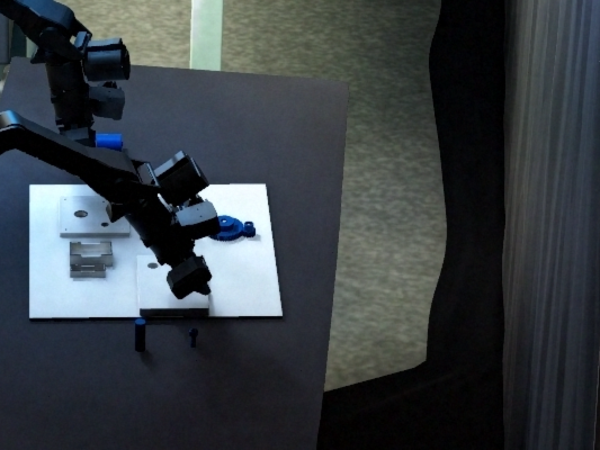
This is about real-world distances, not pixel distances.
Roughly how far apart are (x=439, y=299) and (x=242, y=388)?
5.893 feet

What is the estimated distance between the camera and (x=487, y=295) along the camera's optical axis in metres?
5.953

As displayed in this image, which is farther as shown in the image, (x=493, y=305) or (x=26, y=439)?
(x=493, y=305)

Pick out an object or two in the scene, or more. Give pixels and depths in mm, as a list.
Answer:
- blue cylindrical peg (140, 336): 4235 mm

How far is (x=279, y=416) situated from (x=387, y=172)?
7.525ft

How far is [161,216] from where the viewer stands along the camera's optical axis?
419.9 cm

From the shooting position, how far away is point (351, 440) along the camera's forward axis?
550.9 cm

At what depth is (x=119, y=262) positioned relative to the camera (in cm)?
444.2

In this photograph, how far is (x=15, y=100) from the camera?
4.866 meters

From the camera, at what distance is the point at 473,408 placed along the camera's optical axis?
18.407 feet

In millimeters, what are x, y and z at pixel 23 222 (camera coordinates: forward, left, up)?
(4541, 441, 4)

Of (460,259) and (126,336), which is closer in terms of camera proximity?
(126,336)

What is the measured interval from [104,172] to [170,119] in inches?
28.41

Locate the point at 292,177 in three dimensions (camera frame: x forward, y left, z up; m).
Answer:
(4.694, 0.013, 0.079)

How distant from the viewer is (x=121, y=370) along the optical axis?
4.207 meters

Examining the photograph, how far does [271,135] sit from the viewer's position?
480.5 cm

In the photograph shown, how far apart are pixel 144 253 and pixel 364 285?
1567 mm

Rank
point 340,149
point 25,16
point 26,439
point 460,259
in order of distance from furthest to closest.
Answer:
point 460,259 → point 340,149 → point 25,16 → point 26,439
